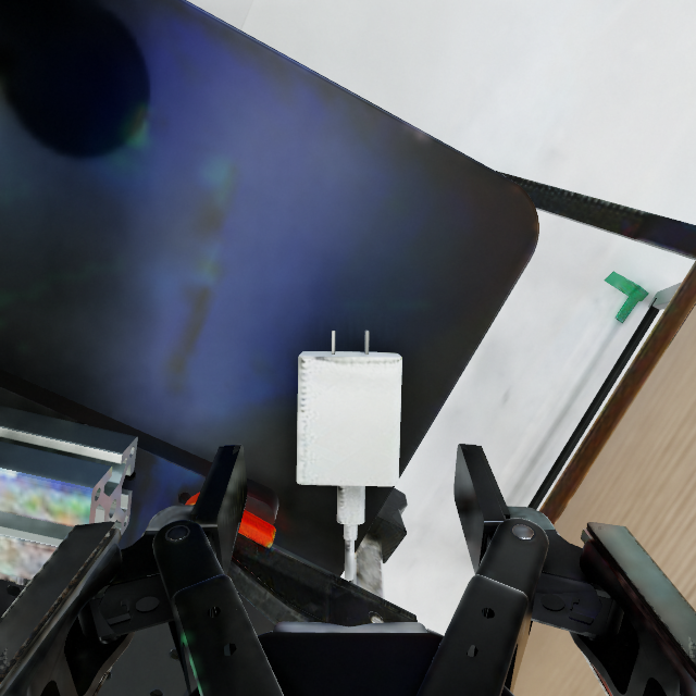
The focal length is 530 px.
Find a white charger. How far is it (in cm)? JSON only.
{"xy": [333, 401], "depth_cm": 18.9}
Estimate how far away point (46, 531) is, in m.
0.183
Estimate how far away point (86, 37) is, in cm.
18.2
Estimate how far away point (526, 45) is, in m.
0.824
